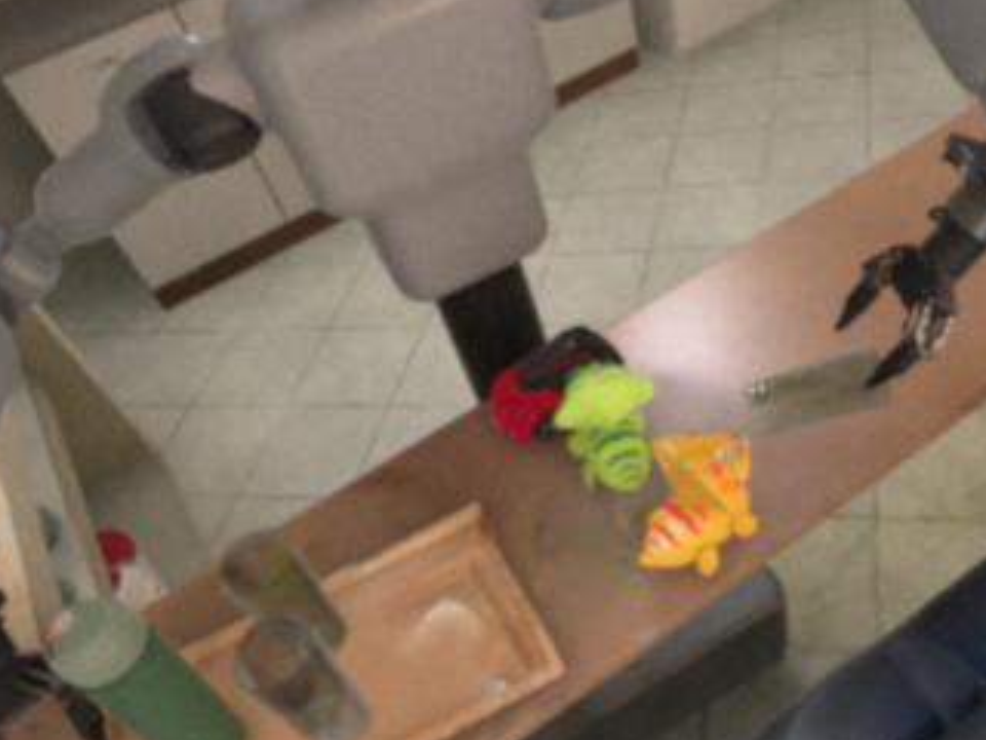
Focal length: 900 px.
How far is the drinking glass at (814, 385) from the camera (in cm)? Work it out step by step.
Physical size ≈ 6.5 cm
Opposite edges: (807, 363), (827, 422)
Size in the image = √((827 − 807)² + (422 − 363)²) = 62 px
Distance = focal length × physical size ÷ size in the image = 900 × 6.5 ÷ 62 = 94.4 cm
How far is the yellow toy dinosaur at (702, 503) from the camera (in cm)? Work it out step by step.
Physical size ≈ 12.0 cm
Opposite edges: (695, 560), (712, 435)
Size in the image = √((712 − 695)² + (560 − 435)²) = 126 px
Distance = focal length × physical size ÷ size in the image = 900 × 12.0 ÷ 126 = 85.7 cm
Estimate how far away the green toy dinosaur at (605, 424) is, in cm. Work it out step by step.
Physical size ≈ 12.6 cm
Opposite edges: (605, 361), (605, 484)
Size in the image = 484 − 361 = 123 px
Distance = focal length × physical size ÷ size in the image = 900 × 12.6 ÷ 123 = 92.2 cm
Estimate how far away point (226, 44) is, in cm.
89.7
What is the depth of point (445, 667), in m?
0.853
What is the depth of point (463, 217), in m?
1.077
